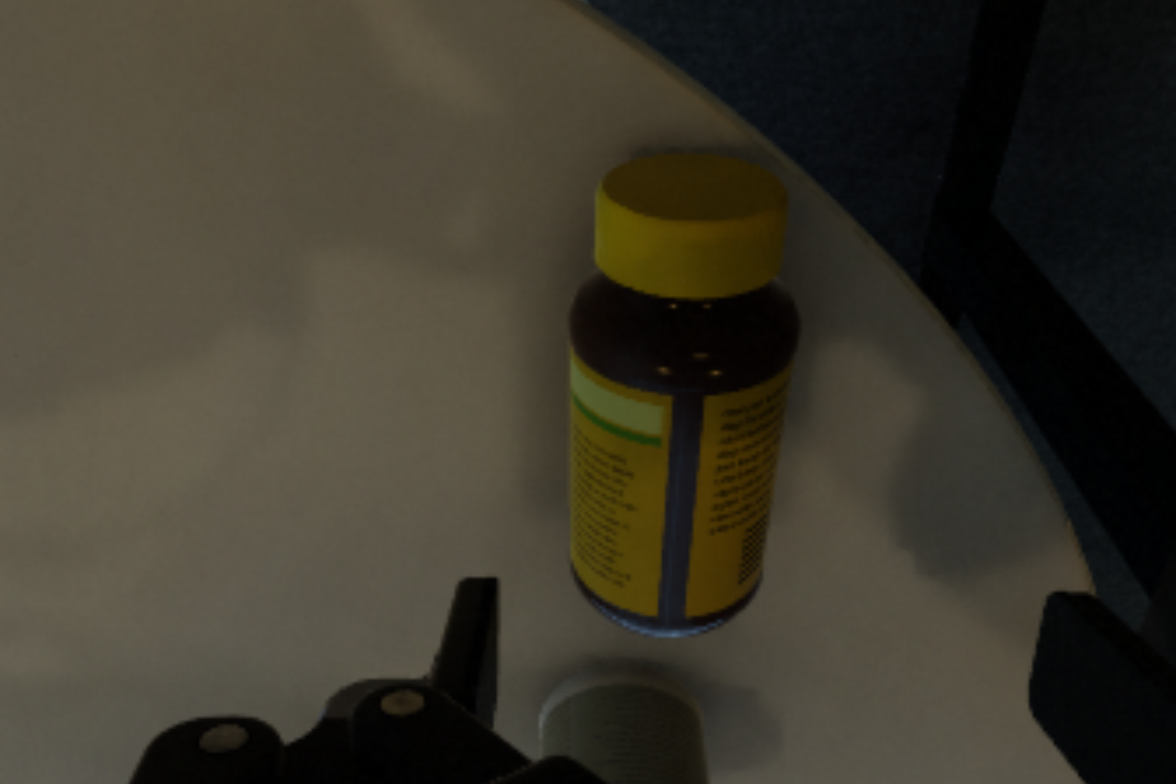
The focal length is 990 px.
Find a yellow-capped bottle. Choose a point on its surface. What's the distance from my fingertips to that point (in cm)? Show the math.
Where the fingertips would meet: pixel (755, 602), depth ~ 16.9 cm
Yellow-capped bottle: pixel (663, 526), depth ~ 21.8 cm
Forward = object depth - fingertip depth = 21.8 - 16.9 = 4.9 cm
Right of the fingertips ~ -1.1 cm
Down from the fingertips ~ -0.9 cm
Distance = sqrt(forward**2 + right**2 + down**2) = sqrt(4.9**2 + (-1.1)**2 + (-0.9)**2) = 5.1 cm
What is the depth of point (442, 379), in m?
0.254
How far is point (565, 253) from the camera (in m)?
0.233
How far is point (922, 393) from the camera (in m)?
0.256
